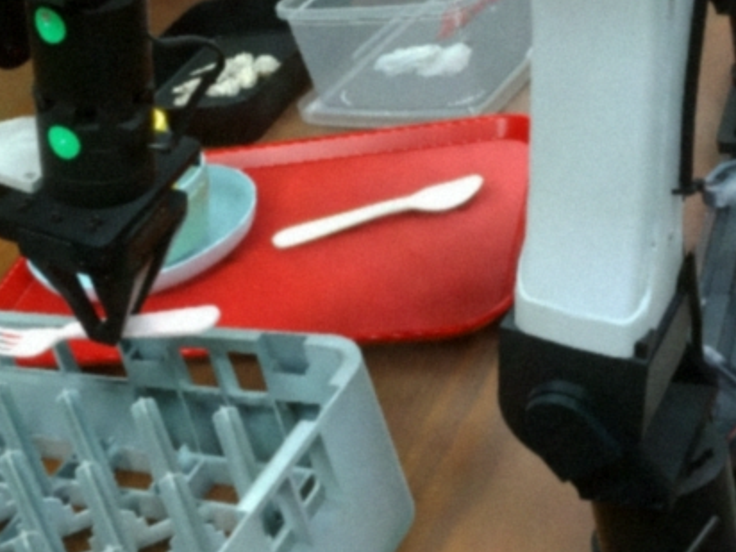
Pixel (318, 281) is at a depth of 101.8 centimetres.
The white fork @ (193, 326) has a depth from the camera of 73.5 centimetres.
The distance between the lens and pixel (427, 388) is 88.6 centimetres.
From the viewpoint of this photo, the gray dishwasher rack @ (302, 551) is 69.7 centimetres away.
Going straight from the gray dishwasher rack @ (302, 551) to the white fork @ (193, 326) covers 12.5 centimetres.
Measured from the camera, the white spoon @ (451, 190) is 107.4 centimetres away.
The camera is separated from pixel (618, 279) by 57.4 centimetres.
